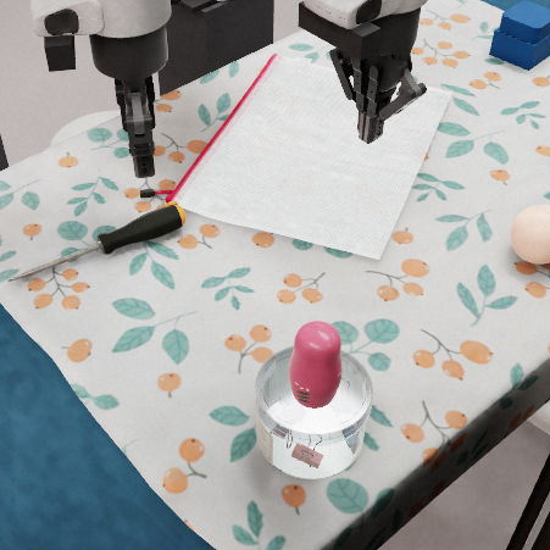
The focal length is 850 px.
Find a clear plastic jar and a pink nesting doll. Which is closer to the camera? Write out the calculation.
Clear plastic jar: at (314, 468), depth ≈ 70.3 cm
Pink nesting doll: at (323, 359), depth ≈ 63.5 cm
Comparison: 63.5 < 70.3
Answer: pink nesting doll
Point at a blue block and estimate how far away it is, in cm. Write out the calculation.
Position in the image: (521, 31)
Opposite edges: (514, 65), (537, 4)
Size in pixels = √((537 − 514)² + (65 − 4)²) = 65 px
Real size ≈ 8.4 cm
Distance from the camera = focal length × real size ÷ size in pixels = 850 × 8.4 ÷ 65 = 109.8 cm
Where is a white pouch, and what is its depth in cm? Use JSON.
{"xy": [318, 196], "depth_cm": 96.7}
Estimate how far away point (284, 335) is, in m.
0.830
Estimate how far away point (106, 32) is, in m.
0.785
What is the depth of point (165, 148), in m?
1.041
